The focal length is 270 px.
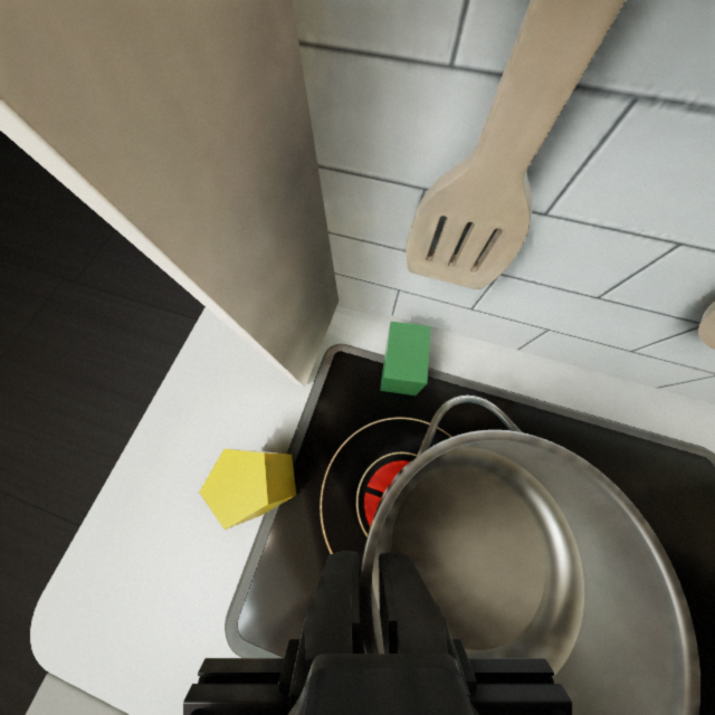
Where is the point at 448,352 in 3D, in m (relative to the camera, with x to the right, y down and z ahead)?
(0.070, -0.004, 0.207)

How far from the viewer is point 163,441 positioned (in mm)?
190

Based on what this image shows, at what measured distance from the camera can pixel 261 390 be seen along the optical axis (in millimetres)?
200

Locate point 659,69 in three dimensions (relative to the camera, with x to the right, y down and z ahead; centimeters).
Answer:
(7.4, -7.1, 6.6)

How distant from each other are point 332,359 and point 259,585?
0.482 ft

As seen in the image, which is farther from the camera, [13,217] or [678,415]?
[13,217]

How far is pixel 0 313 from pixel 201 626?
4.356 ft

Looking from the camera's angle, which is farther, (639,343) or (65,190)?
(65,190)

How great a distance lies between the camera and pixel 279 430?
191 millimetres

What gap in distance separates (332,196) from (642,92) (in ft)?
0.348

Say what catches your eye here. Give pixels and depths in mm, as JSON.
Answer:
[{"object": "yellow block", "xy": [231, 496], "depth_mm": 140}, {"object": "wooden slotted spatula", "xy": [483, 193], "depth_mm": 83}, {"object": "green block", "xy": [400, 342], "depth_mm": 168}]

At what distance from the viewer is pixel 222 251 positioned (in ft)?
0.253

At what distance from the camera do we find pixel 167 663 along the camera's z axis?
0.494 feet

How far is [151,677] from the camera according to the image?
0.488ft

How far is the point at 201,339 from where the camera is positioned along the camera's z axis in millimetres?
215

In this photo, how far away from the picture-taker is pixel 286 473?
0.166 meters

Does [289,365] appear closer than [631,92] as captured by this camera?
No

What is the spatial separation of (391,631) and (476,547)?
0.297 feet
